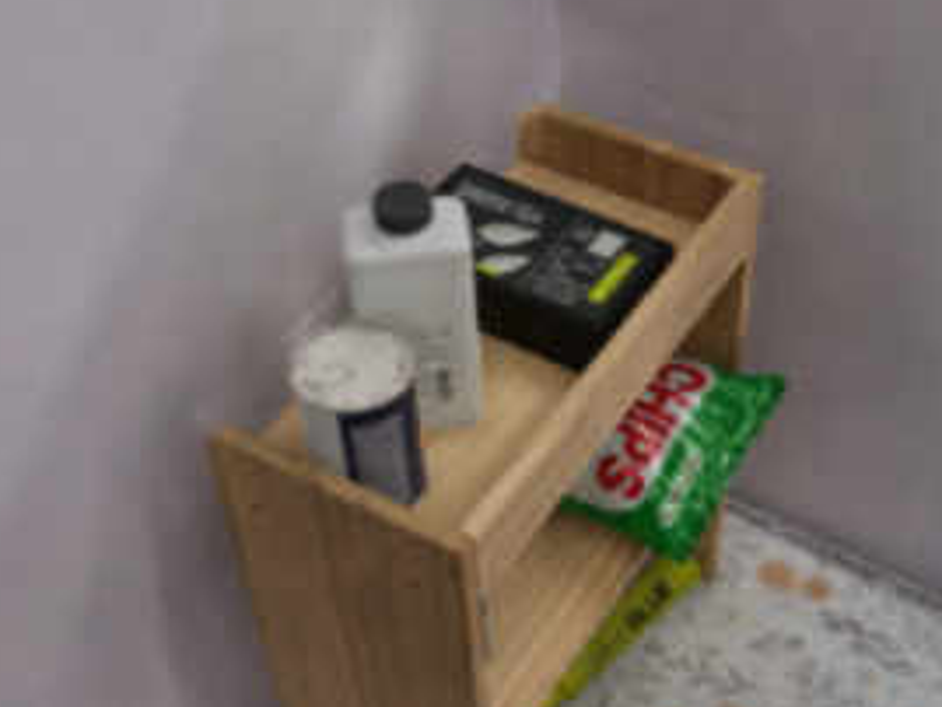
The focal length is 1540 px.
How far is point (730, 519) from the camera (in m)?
1.521
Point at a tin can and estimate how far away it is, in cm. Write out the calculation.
Position in the image: (376, 386)
Opposite edges: (301, 423), (419, 410)
Apparent size = √((419 − 301)² + (423 − 410)²) = 119 px
Actual size ≈ 7.2 cm
Distance from the camera = focal length × actual size ÷ apparent size = 1540 × 7.2 ÷ 119 = 93.2 cm
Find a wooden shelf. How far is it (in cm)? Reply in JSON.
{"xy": [379, 663], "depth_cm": 107.4}
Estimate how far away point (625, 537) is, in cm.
124.3
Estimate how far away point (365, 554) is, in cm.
97.1
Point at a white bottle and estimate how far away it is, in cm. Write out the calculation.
Position in the image: (425, 302)
Opposite edges: (373, 321), (475, 309)
Apparent size = √((475 − 373)² + (321 − 309)²) = 103 px
Actual size ≈ 6.4 cm
Distance from the camera = focal length × actual size ÷ apparent size = 1540 × 6.4 ÷ 103 = 95.7 cm
